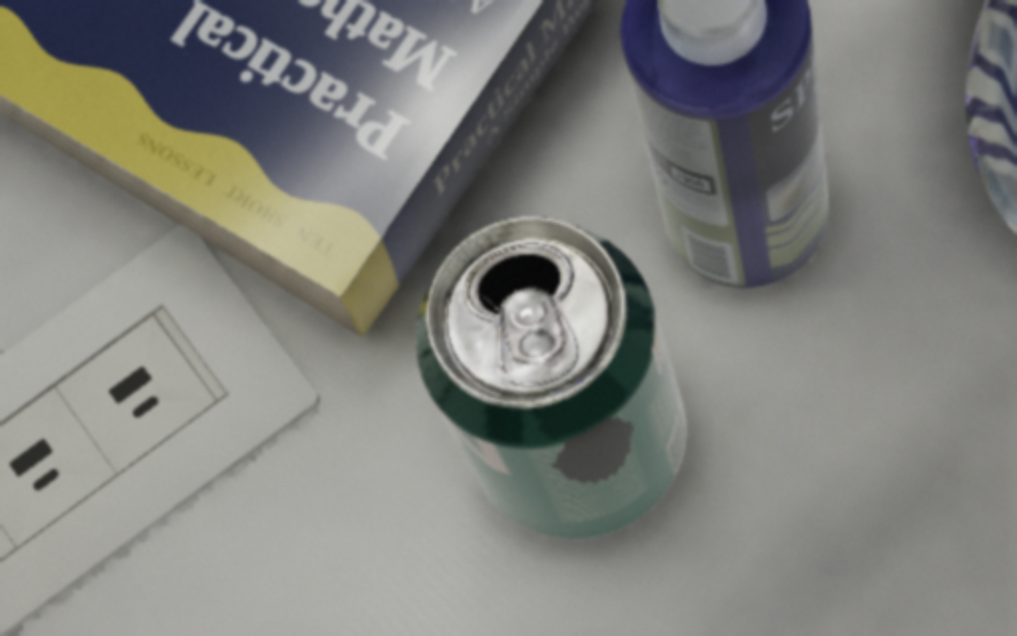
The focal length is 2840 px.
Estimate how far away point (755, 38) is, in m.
0.744
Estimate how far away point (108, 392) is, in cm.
89.1
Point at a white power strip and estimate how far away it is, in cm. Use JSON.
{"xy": [136, 438], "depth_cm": 88.5}
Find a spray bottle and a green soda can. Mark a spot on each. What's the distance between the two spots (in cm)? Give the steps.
Spray bottle: pixel (765, 140), depth ~ 77.1 cm
Green soda can: pixel (505, 360), depth ~ 75.2 cm
Gap across the image ~ 9.2 cm
Depth gap = 77.1 - 75.2 = 1.9 cm
Total distance = sqrt(gap across the image**2 + depth gap**2) = sqrt(9.2**2 + 1.9**2) = 9.4 cm
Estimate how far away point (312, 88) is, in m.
0.872
